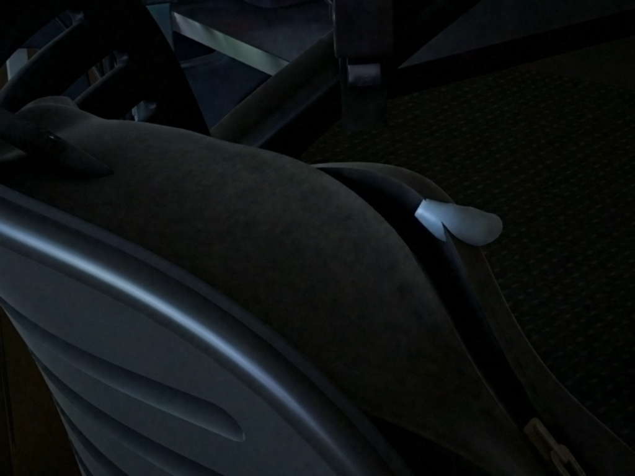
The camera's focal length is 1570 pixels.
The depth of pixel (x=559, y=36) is 963 mm.
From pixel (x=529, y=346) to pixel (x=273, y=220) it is 68 mm.
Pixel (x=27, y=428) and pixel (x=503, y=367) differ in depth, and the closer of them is pixel (x=503, y=367).
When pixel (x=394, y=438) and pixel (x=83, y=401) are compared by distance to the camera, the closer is pixel (x=394, y=438).
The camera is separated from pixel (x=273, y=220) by 380 mm.
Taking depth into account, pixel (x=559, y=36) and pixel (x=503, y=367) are 618 mm apart.
